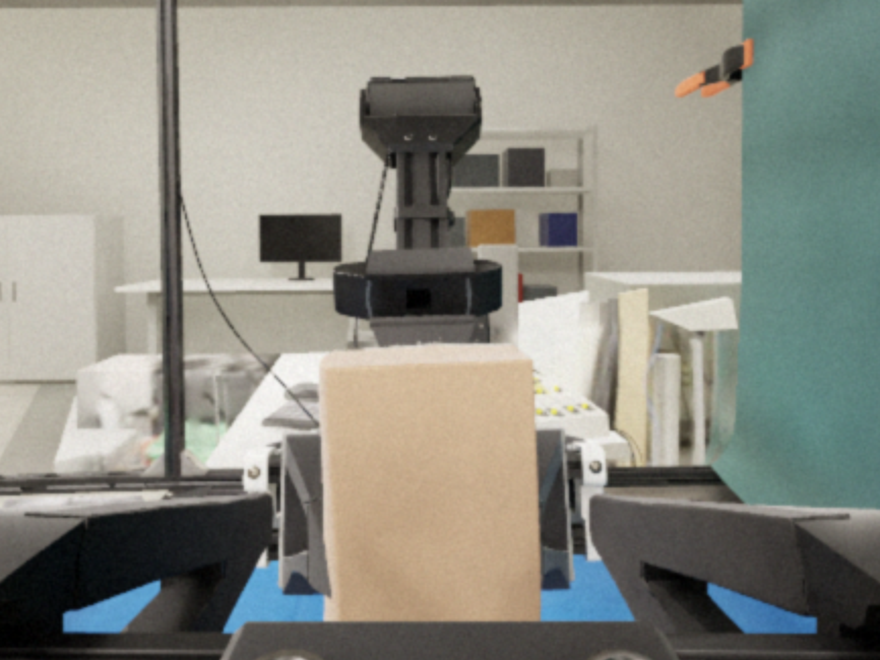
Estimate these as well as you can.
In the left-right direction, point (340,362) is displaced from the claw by 2.6 cm left.
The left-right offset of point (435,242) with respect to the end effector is 0.6 cm right.
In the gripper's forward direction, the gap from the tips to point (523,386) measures 2.4 cm.
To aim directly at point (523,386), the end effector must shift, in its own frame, up.
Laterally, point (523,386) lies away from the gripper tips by 2.5 cm right.
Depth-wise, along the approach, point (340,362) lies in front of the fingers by 3.5 cm.
